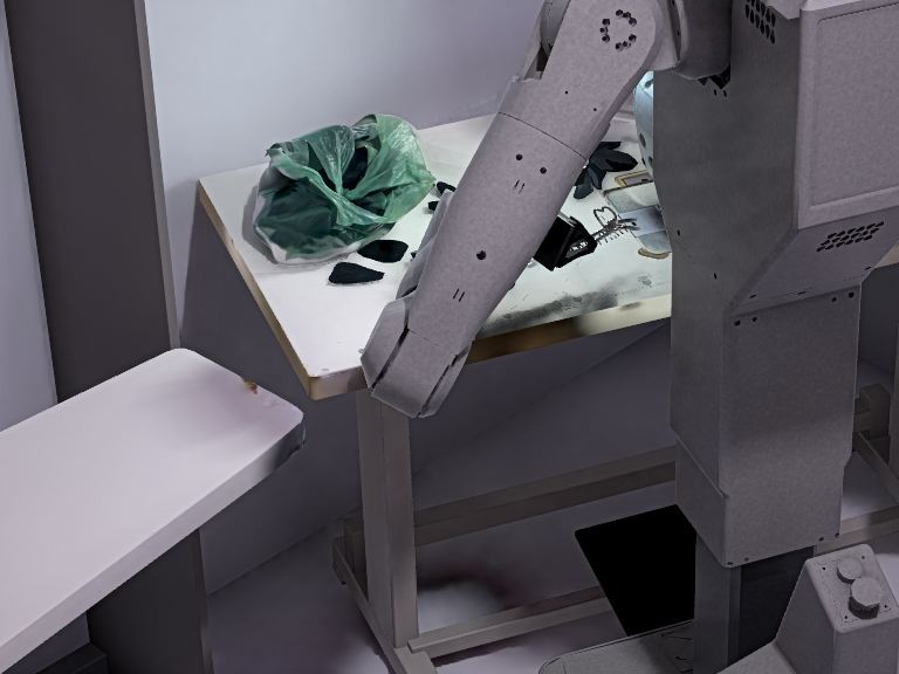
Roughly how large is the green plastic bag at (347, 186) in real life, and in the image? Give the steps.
Actual span ≈ 26.0 cm
Edge pixels: (252, 218), (430, 159)
Apparent span = √((430 - 252)² + (218 - 159)²) = 188 px
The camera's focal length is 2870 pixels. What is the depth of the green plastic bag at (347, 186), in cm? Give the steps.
Depth = focal length · actual span / apparent span = 2870 · 26.0 / 188 = 396.9 cm
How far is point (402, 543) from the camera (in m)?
4.142
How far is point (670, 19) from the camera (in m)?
3.184
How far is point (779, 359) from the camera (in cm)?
345.1
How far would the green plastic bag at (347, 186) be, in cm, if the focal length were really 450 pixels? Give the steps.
Depth = focal length · actual span / apparent span = 450 · 26.0 / 188 = 62.2 cm
